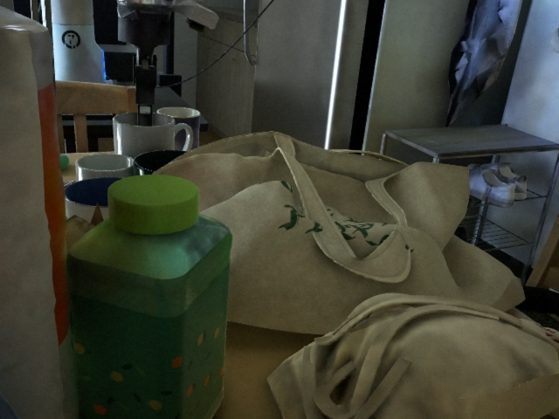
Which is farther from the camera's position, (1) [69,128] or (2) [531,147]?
(2) [531,147]

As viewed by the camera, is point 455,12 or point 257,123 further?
point 257,123

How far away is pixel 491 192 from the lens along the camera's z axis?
76.95 inches

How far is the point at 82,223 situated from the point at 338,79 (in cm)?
159.6

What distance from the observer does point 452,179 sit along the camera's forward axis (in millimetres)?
697

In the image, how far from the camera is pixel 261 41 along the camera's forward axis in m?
2.444

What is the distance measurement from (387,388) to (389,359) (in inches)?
1.11

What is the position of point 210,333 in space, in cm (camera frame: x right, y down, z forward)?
(-4.9, 8.8, 37.8)

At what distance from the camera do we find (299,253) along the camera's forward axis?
496 mm

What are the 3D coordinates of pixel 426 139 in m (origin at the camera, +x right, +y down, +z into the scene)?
(0.532, -0.254, 1.945)

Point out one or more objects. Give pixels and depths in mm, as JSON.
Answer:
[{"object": "white shoe", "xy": [498, 191], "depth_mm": 1932}]

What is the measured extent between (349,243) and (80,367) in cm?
25.9

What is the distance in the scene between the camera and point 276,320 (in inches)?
19.74

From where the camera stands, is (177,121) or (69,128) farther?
(69,128)

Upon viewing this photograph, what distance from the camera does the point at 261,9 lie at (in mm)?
2410

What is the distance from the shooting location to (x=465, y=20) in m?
2.012

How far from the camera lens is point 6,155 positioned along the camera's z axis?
241 mm

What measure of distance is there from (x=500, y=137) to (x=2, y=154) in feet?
6.784
